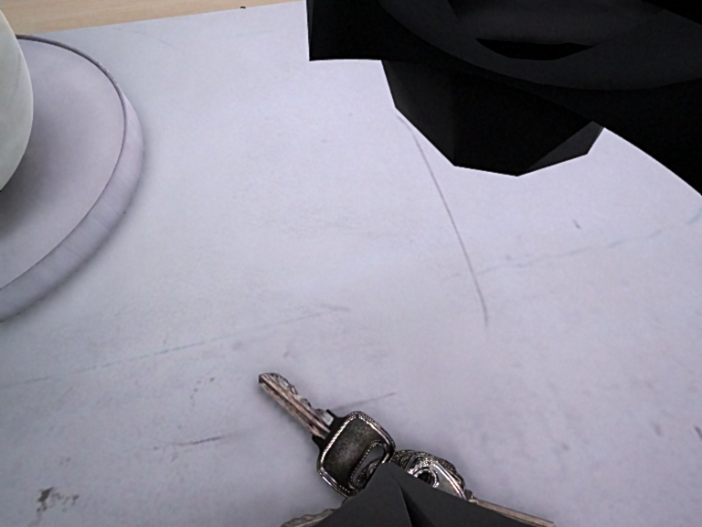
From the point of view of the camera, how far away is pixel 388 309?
0.479ft

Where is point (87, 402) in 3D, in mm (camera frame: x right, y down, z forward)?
(-94, 49, 130)

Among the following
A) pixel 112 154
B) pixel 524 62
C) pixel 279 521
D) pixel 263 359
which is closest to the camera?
pixel 524 62

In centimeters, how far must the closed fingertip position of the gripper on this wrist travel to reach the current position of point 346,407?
2.8

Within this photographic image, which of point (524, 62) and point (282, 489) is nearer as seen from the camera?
point (524, 62)

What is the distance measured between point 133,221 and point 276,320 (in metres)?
0.080

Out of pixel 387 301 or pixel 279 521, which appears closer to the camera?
pixel 279 521

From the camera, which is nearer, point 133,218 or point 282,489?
point 282,489

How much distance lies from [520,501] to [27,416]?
0.170 meters

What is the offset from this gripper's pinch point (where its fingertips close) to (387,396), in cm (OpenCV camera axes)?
(0.2, -1.9, 2.1)

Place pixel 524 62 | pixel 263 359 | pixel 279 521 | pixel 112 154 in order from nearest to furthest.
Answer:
pixel 524 62
pixel 279 521
pixel 263 359
pixel 112 154

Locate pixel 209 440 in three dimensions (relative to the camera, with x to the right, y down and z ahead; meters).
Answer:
(-0.048, 0.061, 0.125)

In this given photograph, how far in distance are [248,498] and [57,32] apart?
0.273 metres

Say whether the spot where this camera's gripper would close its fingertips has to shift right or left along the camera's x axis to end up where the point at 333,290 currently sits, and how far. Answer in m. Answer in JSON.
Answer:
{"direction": "left", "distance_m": 0.018}

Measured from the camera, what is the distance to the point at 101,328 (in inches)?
5.55

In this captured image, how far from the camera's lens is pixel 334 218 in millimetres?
164

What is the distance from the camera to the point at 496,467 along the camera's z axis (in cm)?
12.3

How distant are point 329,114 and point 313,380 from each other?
0.133 m

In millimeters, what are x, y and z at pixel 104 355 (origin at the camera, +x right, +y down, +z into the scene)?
(-92, 34, 137)

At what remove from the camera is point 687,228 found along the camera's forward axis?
16.4 cm

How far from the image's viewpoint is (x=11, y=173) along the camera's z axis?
0.454 ft

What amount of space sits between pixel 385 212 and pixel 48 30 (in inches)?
10.62

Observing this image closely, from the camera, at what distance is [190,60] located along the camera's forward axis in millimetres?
207

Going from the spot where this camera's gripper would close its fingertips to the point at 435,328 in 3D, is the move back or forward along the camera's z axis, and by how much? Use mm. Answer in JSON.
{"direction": "forward", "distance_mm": 32}

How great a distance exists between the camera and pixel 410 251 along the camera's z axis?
0.157 metres

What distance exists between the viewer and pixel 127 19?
25.3 centimetres

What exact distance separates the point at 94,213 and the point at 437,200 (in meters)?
0.146
